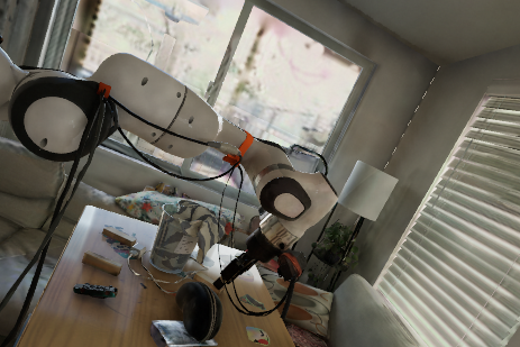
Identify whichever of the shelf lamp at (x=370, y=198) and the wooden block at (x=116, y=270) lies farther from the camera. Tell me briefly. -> It would be the shelf lamp.
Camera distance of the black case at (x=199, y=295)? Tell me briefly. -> It's roughly 67.5 cm from the lens.
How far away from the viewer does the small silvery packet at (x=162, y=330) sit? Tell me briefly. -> The small silvery packet at (x=162, y=330) sits about 63.4 cm away.
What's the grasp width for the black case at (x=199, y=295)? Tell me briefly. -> The black case at (x=199, y=295): about 7.1 cm.
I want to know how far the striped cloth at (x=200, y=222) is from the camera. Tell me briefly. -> Looks like 81.2 cm.
